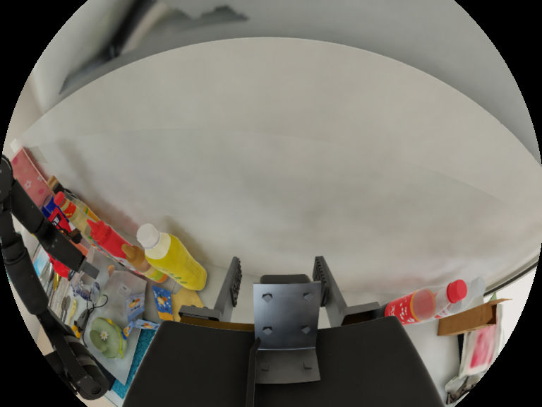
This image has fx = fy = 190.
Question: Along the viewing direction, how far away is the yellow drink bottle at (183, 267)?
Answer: 10.7 inches

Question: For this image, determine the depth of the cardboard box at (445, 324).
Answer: 9.8 inches

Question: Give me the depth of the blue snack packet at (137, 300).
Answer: 12.0 inches

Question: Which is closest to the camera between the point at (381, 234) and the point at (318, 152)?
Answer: The point at (318, 152)

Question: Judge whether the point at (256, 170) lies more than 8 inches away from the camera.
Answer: No

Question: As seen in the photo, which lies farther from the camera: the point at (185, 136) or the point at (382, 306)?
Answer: The point at (382, 306)

